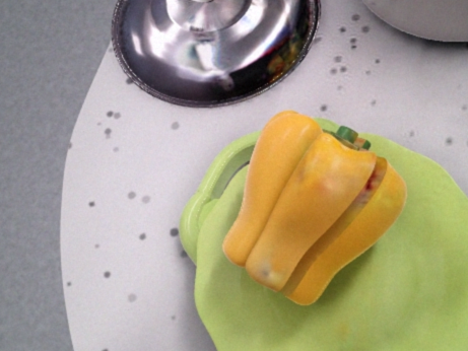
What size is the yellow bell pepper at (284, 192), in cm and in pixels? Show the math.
True span ≈ 4.8 cm
Opposite edges: (231, 262), (333, 131)
Span in pixels = √((333 - 231)² + (262 - 131)²) = 166 px
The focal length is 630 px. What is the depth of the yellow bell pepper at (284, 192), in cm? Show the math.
Distance = focal length × true span / span in pixels = 630 × 4.8 / 166 = 18.2 cm
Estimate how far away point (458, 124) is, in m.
0.239
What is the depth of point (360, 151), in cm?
17.6
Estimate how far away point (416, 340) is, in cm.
19.5
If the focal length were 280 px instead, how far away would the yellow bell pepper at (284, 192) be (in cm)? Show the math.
Distance = focal length × true span / span in pixels = 280 × 4.8 / 166 = 8.1 cm
